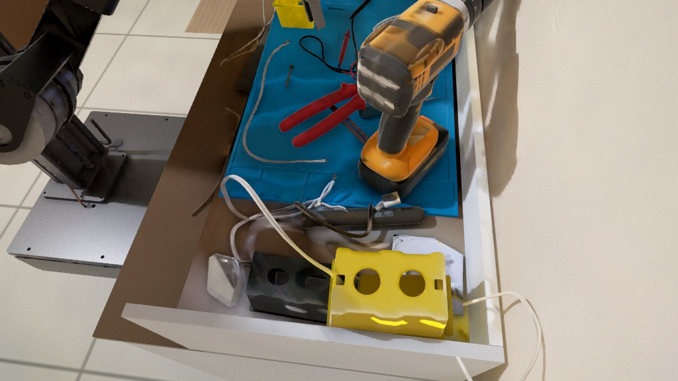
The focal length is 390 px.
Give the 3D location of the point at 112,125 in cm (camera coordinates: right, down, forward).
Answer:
(-72.3, -20.9, 123.7)

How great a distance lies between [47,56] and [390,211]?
365 mm

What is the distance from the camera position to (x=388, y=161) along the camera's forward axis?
444 millimetres

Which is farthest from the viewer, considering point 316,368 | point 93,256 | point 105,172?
point 105,172

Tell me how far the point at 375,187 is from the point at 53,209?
103.2cm

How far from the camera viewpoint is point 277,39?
663 mm

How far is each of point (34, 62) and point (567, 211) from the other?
414mm

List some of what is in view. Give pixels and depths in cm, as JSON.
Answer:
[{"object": "white cable", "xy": [223, 183], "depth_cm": 41.7}, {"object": "yellow box", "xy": [385, 303], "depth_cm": 32.6}, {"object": "red-handled pliers", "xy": [314, 108], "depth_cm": 55.2}, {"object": "black wall box", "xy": [292, 298], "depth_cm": 37.8}]

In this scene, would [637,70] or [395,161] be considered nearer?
[637,70]

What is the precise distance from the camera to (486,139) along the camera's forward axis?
45.9cm

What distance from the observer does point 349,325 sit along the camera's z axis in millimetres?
347

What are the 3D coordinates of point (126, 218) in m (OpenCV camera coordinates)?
(-0.579, 0.077, 1.056)

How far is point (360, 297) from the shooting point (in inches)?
12.93

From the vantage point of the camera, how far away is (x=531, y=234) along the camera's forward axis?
12.04 inches

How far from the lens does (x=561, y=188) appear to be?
26.2 centimetres

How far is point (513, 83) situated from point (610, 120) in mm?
180

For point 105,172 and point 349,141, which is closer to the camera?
point 349,141

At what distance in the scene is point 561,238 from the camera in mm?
256
